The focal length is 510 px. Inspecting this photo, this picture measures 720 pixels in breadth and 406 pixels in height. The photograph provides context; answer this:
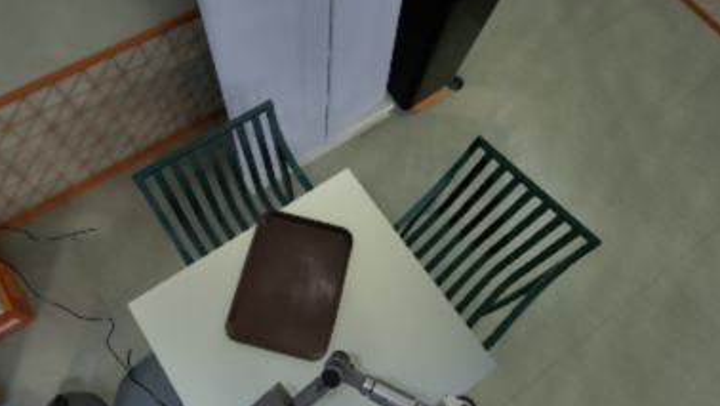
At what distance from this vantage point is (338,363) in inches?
46.34

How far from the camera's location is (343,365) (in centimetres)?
118.5

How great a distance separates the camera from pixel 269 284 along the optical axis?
151.2 cm

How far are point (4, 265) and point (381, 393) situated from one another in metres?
1.804

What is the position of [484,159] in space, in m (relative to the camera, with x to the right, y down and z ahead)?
(0.430, -0.151, 1.789)

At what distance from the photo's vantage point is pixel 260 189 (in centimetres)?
195.1

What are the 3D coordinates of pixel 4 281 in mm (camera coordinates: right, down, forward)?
(-1446, 319, 1974)

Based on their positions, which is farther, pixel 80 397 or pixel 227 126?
pixel 227 126

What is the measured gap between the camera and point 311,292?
1.520 metres

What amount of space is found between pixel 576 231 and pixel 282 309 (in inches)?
38.17

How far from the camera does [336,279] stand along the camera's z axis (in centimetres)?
154.5

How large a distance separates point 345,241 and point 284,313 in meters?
0.291

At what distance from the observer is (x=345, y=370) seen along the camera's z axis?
1.186 meters

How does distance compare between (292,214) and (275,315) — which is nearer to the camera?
(275,315)

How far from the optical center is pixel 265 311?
1.482 m

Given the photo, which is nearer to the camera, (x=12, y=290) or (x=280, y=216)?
(x=280, y=216)

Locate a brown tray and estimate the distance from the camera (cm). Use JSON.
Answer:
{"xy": [305, 290], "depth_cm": 152.0}

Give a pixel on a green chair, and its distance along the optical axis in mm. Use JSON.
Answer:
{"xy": [517, 178], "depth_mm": 1726}

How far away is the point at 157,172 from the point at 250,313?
0.540 metres
